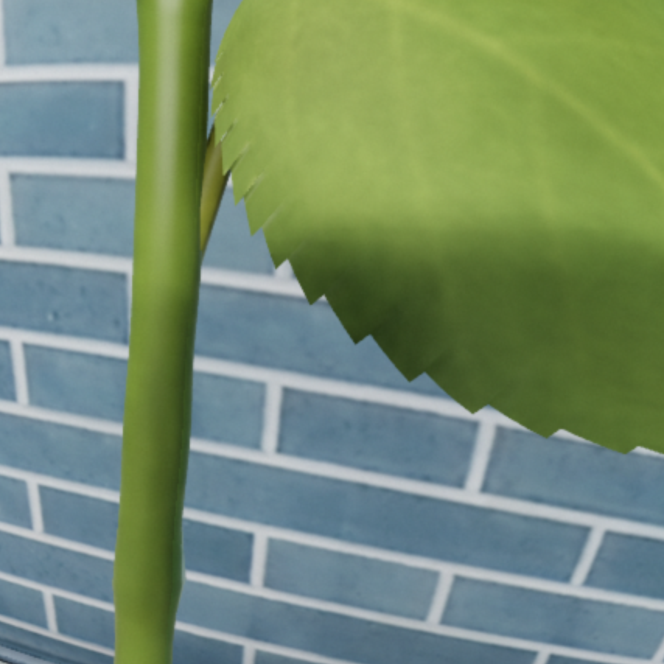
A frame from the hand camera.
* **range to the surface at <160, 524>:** 6.0 cm
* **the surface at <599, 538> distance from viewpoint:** 31.8 cm
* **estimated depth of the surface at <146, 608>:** 6.0 cm
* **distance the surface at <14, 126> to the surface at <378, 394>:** 19.0 cm
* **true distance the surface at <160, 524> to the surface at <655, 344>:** 4.2 cm
